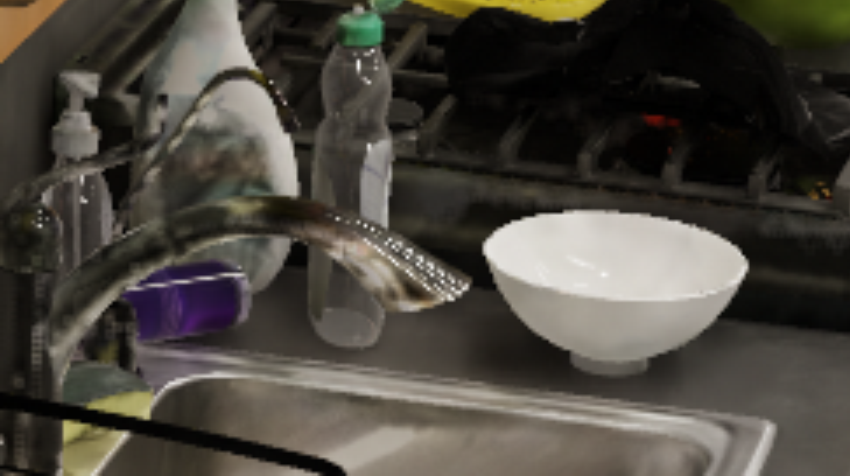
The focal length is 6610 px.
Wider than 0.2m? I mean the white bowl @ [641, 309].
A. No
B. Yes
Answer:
A
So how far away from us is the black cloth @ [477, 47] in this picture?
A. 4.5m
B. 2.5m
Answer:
A
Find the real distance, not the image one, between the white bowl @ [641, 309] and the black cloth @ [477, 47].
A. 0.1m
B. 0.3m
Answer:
B
